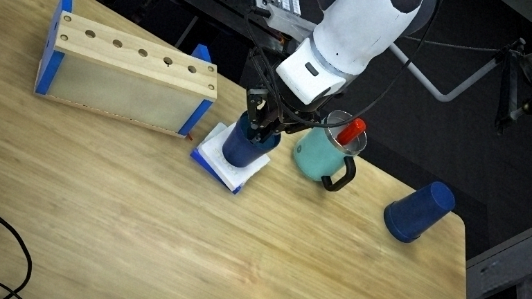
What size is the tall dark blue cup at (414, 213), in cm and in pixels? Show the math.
Actual size ≈ 13.6 cm
Opposite edges: (389, 230), (450, 190)
Size in pixels = √((450 - 389)² + (230 - 190)²) = 73 px
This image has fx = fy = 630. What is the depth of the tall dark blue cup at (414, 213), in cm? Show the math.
Depth = focal length × actual size / size in pixels = 630 × 13.6 / 73 = 117.4 cm
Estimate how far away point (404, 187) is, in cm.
129.8
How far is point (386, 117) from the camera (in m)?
2.795
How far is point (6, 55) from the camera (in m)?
0.958
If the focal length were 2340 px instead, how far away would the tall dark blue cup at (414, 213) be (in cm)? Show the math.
Depth = focal length × actual size / size in pixels = 2340 × 13.6 / 73 = 435.9 cm
